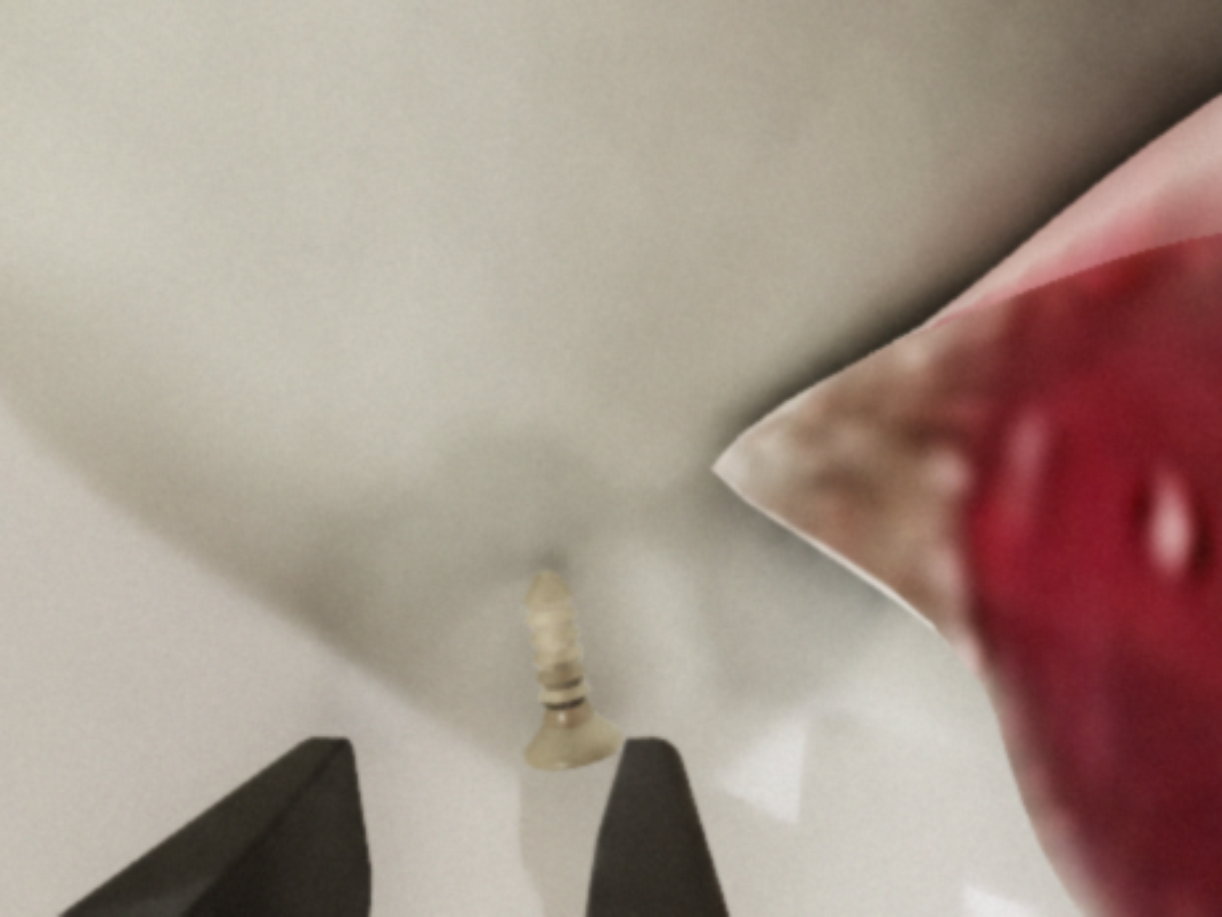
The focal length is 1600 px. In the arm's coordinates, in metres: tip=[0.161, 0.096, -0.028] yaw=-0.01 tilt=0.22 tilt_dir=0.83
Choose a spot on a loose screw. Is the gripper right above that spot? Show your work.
Loose screw: at (552, 632)
Spot straight below the gripper: (503, 667)
Error right in the picture: about 0.004 m
Error up in the picture: about 0.005 m
Picture right, in the arm's axes = (cos(yaw), sin(yaw)) = (cos(-0.01), sin(-0.01)) = (1.000, -0.010)
Picture up, in the arm's axes = (-sin(yaw), cos(yaw)) = (0.010, 1.000)
Move = error right * picture right + error up * picture up = 0.004 * (1.000, -0.010) + 0.005 * (0.010, 1.000) = (0.004, 0.005) m
New position = tip + move = (0.161, 0.096) + (0.004, 0.005) = (0.165, 0.101) m
Distance to move = sqrt(0.004^2 + 0.005^2) = 0.006 m
Lined up (within 0.02 m)? 0.006 < 0.02, so yes
